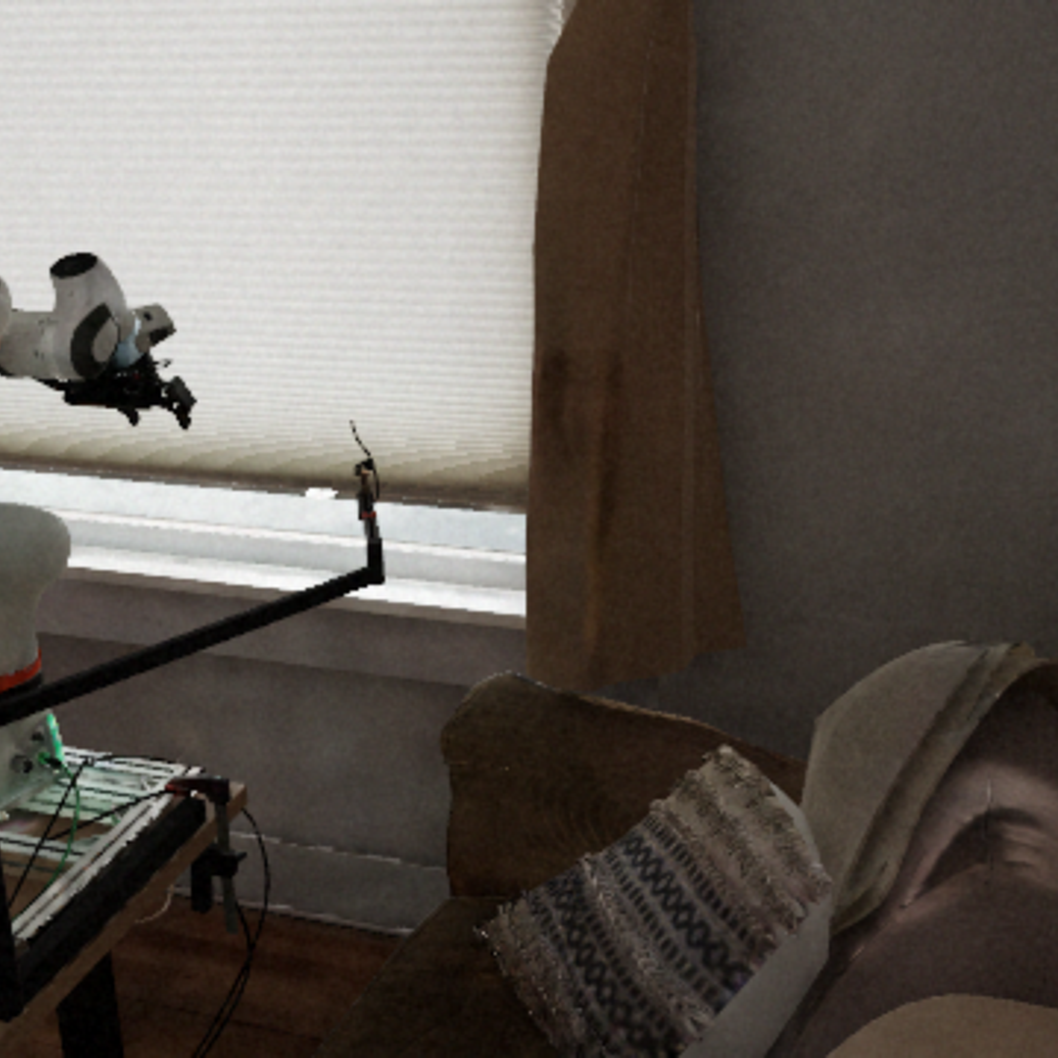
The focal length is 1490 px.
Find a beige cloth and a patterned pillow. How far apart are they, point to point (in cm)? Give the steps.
Beige cloth: at (844, 800), depth ≈ 186.5 cm
Patterned pillow: at (580, 950), depth ≈ 197.4 cm
Gap in the image plane ≈ 39.0 cm
Depth gap = 197.4 - 186.5 = 10.9 cm
Straight-line distance = √(gap in the image plane² + depth gap²) = √(39.0² + 10.9²) = 40.5 cm
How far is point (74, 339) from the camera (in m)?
2.072
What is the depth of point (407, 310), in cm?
241.5
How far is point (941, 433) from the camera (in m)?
2.336
